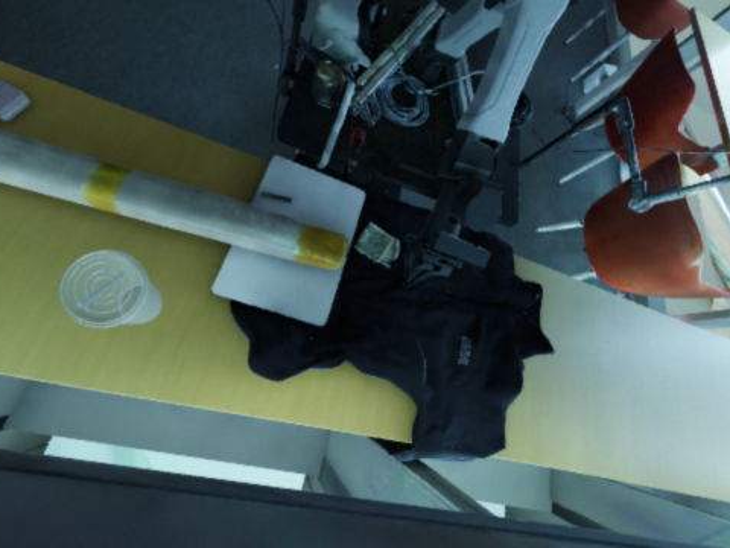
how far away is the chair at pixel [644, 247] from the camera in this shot 1227 millimeters
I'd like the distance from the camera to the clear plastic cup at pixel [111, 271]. 374 millimeters
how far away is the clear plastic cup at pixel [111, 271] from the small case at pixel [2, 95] 395 millimeters
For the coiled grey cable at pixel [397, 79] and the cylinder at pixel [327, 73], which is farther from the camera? the coiled grey cable
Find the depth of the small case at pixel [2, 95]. 477 millimeters
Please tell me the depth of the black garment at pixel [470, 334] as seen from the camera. 618 millimeters
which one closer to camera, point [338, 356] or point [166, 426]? point [338, 356]
